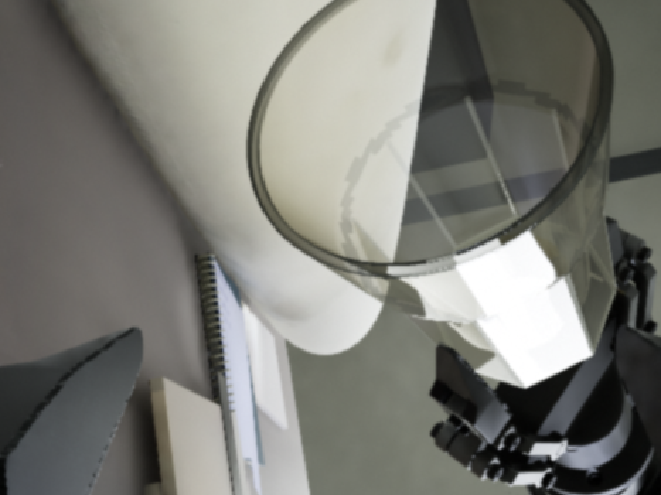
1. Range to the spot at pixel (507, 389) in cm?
Approximately 35 cm.
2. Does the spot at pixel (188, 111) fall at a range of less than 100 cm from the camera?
yes
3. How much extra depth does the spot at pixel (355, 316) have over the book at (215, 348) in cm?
22 cm behind.
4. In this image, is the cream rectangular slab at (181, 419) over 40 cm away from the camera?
yes
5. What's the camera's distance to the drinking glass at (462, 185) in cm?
Maybe 28 cm.
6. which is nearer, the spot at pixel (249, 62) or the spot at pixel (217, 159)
The spot at pixel (249, 62).
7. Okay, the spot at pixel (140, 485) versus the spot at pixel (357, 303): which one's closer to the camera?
Looks like the spot at pixel (140, 485).
